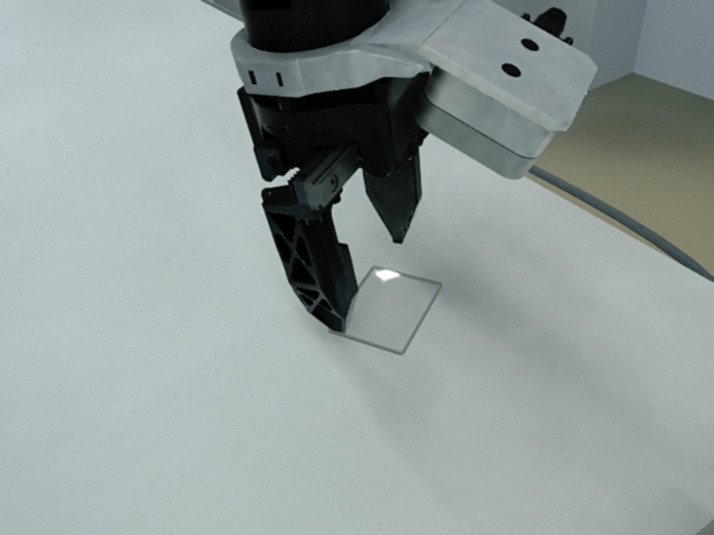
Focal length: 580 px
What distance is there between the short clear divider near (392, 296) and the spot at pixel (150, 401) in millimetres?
125mm.

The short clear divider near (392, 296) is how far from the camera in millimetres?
293mm.

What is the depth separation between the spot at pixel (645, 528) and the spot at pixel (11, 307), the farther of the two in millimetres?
126mm.

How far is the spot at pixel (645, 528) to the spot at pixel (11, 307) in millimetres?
323mm.

